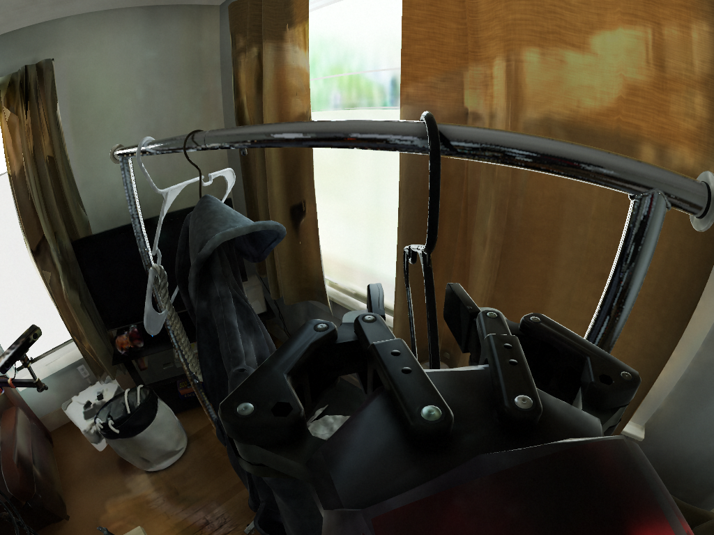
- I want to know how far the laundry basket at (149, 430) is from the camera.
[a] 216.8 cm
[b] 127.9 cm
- [b]
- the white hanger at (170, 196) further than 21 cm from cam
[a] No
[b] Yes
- [b]
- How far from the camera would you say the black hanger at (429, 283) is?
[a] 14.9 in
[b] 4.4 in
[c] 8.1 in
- [c]
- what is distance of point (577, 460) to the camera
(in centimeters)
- 3.1 cm.
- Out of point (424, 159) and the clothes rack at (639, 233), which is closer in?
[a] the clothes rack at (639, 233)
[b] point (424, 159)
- [a]
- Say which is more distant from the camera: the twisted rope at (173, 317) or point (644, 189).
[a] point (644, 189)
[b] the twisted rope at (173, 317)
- [b]
